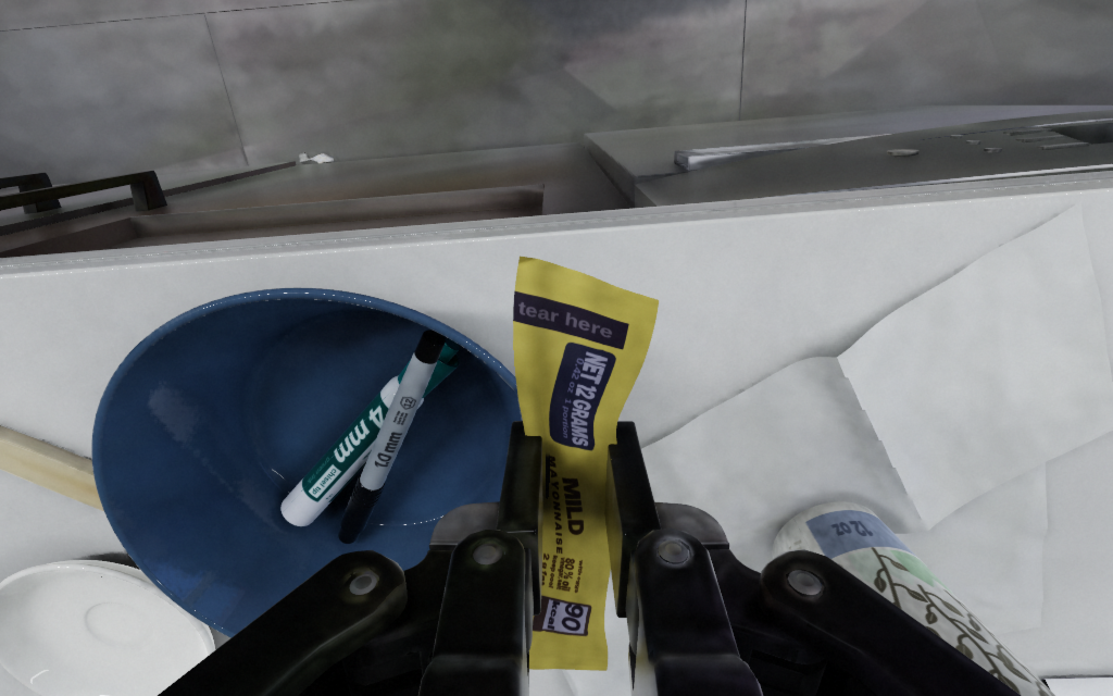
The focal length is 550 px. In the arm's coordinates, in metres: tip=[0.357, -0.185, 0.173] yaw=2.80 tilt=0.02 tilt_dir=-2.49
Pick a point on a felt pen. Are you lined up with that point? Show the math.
Felt pen: pixel (387, 454)
Going straight down, the gripper lands at: (562, 294)
Error right in the image: about -0.076 m
Error up in the image: about -0.059 m
Image right, in the arm's axes = (cos(yaw), sin(yaw)) = (cos(2.80), sin(2.80)) = (-0.942, 0.335)
Image up, in the arm's axes = (-sin(yaw), cos(yaw)) = (-0.335, -0.942)
Move = error right * image right + error up * image up = -0.076 * (-0.942, 0.335) + (-0.059) * (-0.335, -0.942) = (0.091, 0.030) m
Goal = tip + move = (0.357, -0.185) + (0.091, 0.030) = (0.448, -0.155) m
Length of the move = sqrt(0.091^2 + 0.030^2) = 0.096 m
Lined up (within 0.02 m)? 0.096 >= 0.02, so no
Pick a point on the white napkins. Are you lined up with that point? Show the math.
White napkins: pixel (1005, 399)
Going straight down, the gripper lands at: (562, 294)
Error right in the image: about 0.212 m
Error up in the image: about -0.053 m
Image right, in the arm's axes = (cos(yaw), sin(yaw)) = (cos(2.80), sin(2.80)) = (-0.942, 0.335)
Image up, in the arm's axes = (-sin(yaw), cos(yaw)) = (-0.335, -0.942)
Move = error right * image right + error up * image up = 0.212 * (-0.942, 0.335) + (-0.053) * (-0.335, -0.942) = (-0.182, 0.121) m
Goal = tip + move = (0.357, -0.185) + (-0.182, 0.121) = (0.175, -0.064) m
Length of the move = sqrt((-0.182)^2 + 0.121^2) = 0.219 m
Lined up (within 0.02 m)? 0.219 >= 0.02, so no
